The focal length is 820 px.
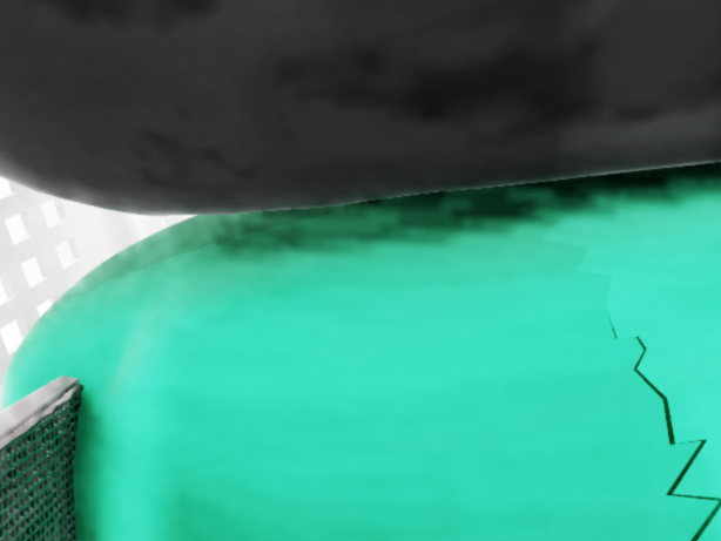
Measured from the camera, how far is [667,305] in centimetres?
7.6

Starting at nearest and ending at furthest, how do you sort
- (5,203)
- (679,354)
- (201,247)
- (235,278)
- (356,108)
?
(679,354), (356,108), (235,278), (201,247), (5,203)

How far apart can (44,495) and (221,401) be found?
29 mm

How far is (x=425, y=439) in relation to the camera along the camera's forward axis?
0.281 ft

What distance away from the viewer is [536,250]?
9.6cm

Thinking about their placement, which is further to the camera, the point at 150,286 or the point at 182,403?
the point at 150,286

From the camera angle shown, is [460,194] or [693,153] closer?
[693,153]

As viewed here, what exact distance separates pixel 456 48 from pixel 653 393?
40mm

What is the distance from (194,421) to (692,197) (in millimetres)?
67

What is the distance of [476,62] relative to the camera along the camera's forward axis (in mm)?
86

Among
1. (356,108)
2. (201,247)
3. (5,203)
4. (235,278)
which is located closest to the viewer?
(356,108)

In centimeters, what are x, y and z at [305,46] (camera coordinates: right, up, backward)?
(-0.6, 2.4, -8.8)

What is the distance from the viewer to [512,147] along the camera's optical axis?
0.300 ft

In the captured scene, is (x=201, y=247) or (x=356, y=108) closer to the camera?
(x=356, y=108)

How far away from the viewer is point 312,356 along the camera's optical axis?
10.2 cm

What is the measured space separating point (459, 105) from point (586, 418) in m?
0.036

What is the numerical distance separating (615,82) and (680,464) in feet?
0.126

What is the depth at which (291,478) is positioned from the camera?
0.316 ft

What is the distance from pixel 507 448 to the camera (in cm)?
7.9

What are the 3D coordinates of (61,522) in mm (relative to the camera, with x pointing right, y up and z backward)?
(-43, -36, -118)

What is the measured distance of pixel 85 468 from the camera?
12.1 cm

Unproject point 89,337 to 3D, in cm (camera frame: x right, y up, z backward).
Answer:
(-4.4, -1.1, -13.3)
